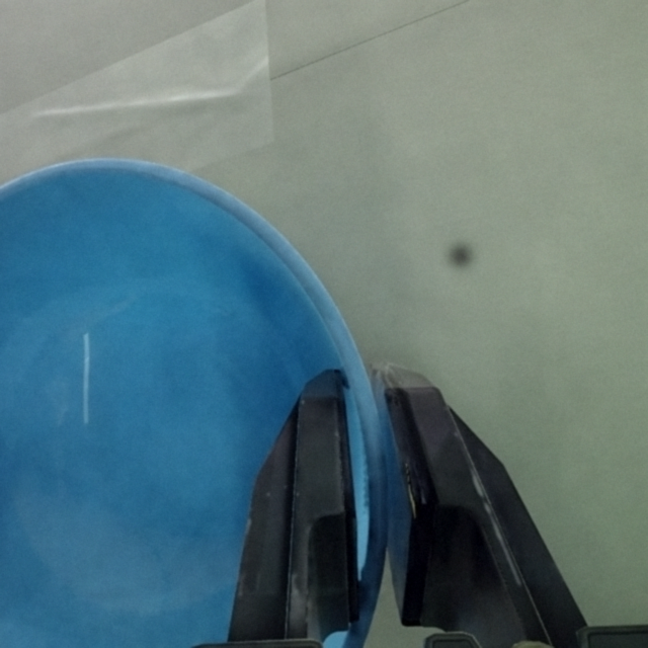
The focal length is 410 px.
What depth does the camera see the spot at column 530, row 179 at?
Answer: 5.0 inches
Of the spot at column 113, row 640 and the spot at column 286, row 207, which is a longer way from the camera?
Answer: The spot at column 286, row 207
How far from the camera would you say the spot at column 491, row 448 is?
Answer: 4.9 inches
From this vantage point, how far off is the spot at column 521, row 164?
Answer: 5.1 inches
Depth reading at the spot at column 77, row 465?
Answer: 5.4 inches
